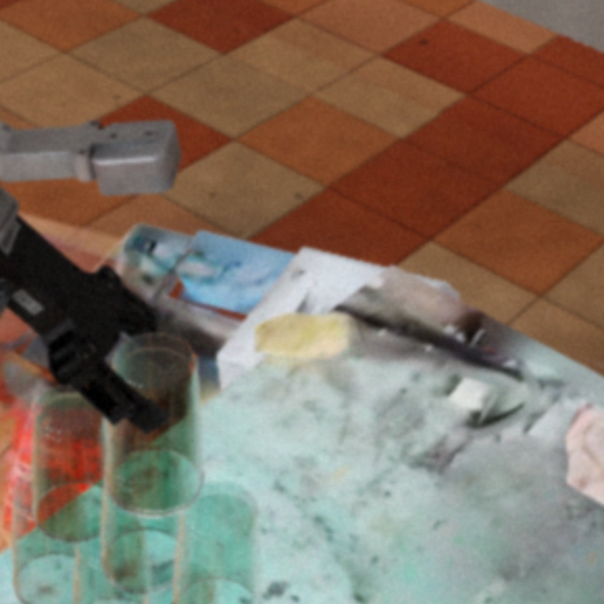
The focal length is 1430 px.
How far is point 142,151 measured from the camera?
0.782 metres

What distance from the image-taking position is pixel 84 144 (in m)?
0.790

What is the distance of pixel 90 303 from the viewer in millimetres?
873

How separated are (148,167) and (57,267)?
118 mm

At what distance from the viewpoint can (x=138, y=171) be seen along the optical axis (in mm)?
782

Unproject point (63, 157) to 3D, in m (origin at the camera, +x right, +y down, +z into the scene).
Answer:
(-0.130, -0.079, 0.789)

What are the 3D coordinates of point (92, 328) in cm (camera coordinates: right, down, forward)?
(-12.5, 1.6, 86.2)

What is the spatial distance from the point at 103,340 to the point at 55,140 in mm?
131

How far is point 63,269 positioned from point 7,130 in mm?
99

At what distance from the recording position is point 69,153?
2.583 feet

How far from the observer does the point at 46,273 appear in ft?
2.799

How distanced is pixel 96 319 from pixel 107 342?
0.016 metres

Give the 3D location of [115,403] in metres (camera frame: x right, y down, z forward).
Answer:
(-0.113, 0.061, 0.873)

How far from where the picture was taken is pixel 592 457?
1327 mm

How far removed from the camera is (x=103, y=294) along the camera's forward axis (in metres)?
0.887

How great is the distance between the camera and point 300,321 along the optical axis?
1.439 m
